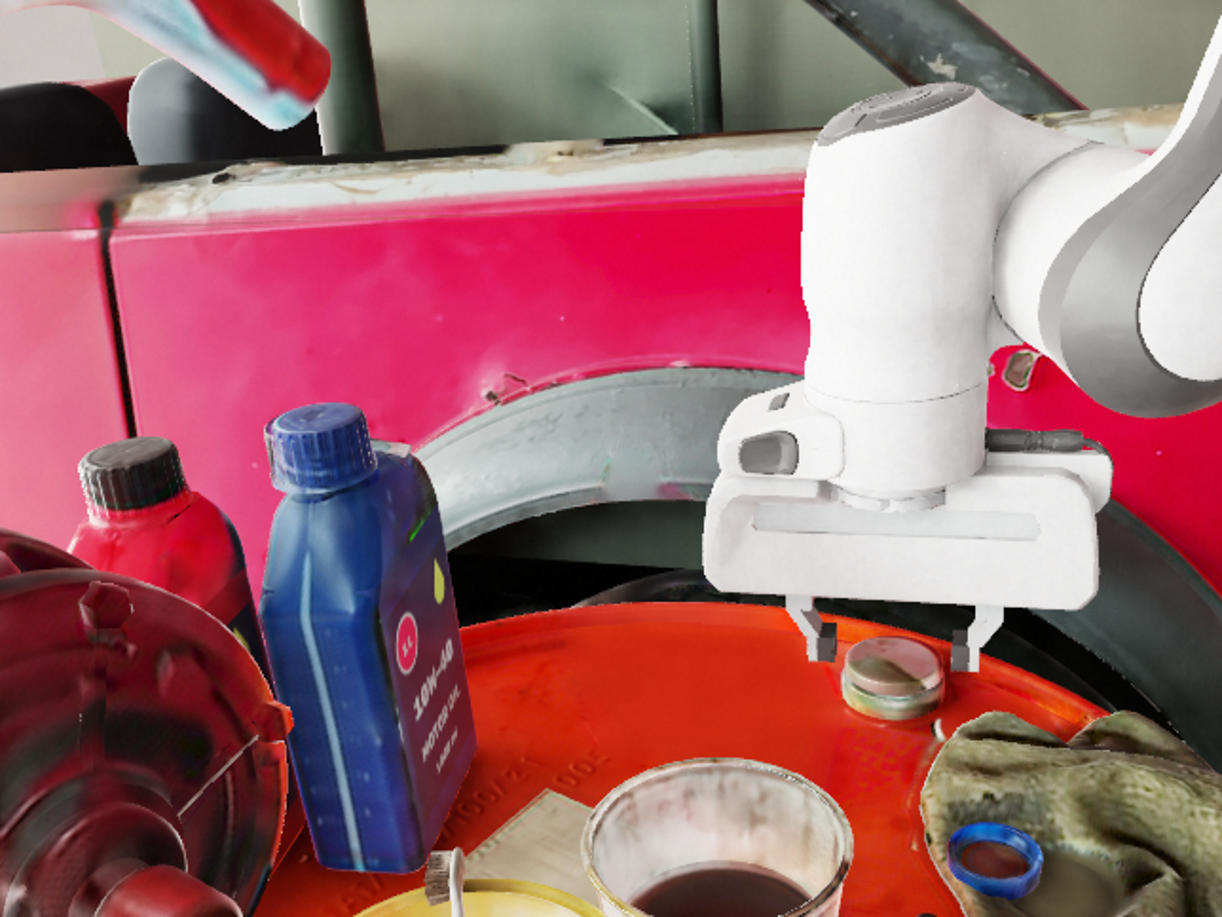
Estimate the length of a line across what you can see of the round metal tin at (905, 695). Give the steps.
Real size ~ 5.5 cm
Opposite edges: (842, 690), (942, 699)
Size in the image = sqrt((942 - 842)**2 + (699 - 690)**2) = 100 px
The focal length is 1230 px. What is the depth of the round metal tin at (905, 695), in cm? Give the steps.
Distance from the camera = focal length * real size / size in the image = 1230 * 5.5 / 100 = 67.7 cm
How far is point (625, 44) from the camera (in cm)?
220.0
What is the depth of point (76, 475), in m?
1.110
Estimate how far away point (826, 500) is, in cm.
63.1
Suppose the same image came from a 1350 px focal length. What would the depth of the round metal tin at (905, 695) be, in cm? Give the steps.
Distance from the camera = focal length * real size / size in the image = 1350 * 5.5 / 100 = 74.2 cm
